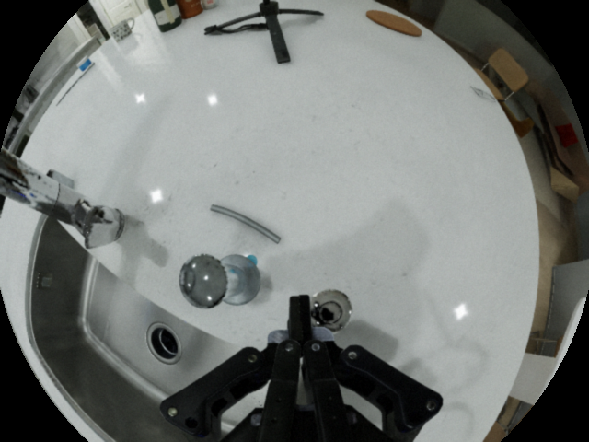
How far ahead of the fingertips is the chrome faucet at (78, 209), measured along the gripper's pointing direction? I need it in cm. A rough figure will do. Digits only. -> 3
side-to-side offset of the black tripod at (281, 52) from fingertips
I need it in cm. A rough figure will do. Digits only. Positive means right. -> -3
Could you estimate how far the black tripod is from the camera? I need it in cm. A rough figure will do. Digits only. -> 29
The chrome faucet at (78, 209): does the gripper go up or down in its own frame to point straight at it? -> up
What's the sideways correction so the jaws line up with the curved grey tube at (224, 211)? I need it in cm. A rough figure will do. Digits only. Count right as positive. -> -8
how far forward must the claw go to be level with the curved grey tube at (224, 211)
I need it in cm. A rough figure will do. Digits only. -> 10
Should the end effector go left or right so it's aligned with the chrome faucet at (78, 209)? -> left
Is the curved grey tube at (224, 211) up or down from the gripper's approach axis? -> up
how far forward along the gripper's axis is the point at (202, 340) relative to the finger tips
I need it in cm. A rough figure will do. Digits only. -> 15
